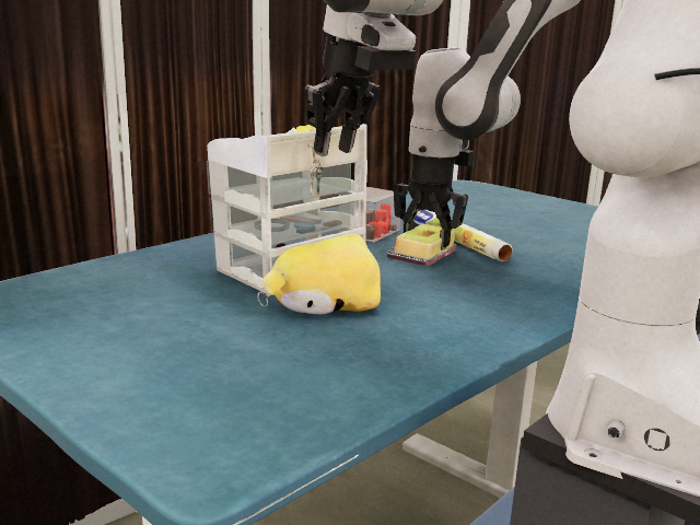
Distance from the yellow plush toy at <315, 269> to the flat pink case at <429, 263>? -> around 0.33 metres
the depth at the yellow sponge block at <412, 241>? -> around 1.32 metres
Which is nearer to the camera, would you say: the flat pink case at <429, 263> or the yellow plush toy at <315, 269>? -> the yellow plush toy
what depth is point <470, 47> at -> around 1.95 metres
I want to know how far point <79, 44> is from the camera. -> around 1.46 metres
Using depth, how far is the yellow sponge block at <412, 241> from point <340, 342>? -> around 0.37 metres
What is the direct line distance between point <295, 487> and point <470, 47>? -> around 1.50 metres
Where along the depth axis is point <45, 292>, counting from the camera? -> around 1.13 metres
